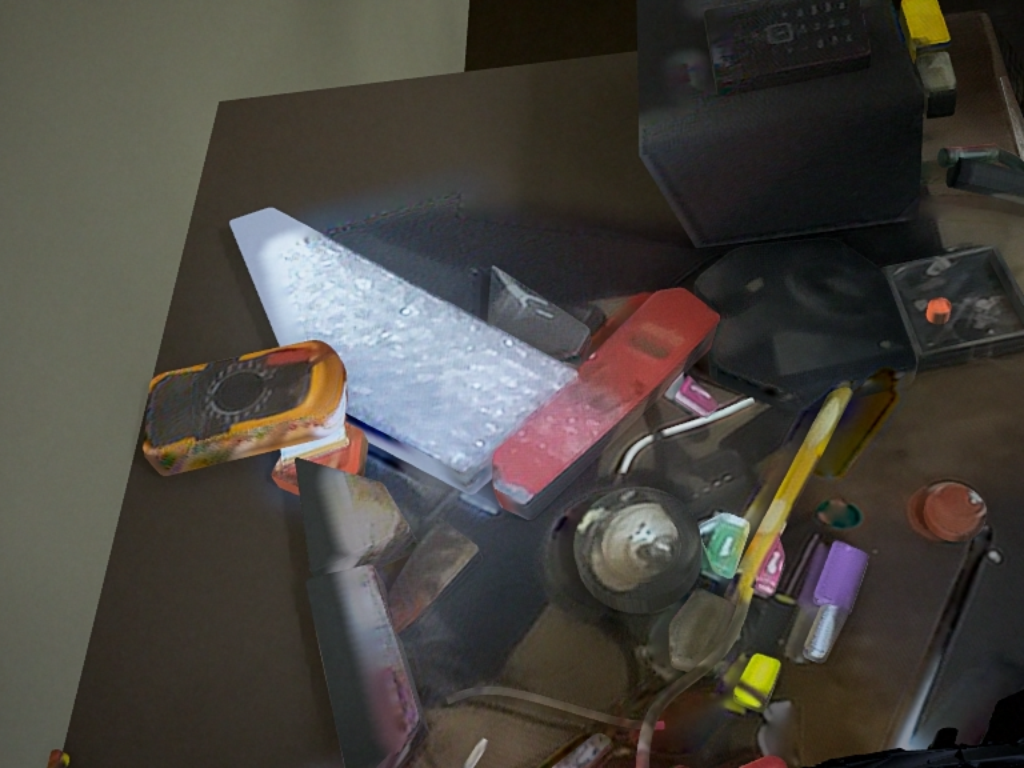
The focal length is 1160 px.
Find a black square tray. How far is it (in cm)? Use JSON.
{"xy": [950, 278], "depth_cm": 69.5}
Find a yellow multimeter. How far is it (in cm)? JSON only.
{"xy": [188, 402], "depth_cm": 70.9}
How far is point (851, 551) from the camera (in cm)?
60.5
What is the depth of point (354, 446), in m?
0.690
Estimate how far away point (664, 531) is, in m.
0.613
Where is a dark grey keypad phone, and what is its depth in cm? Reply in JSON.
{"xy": [739, 39], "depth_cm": 64.4}
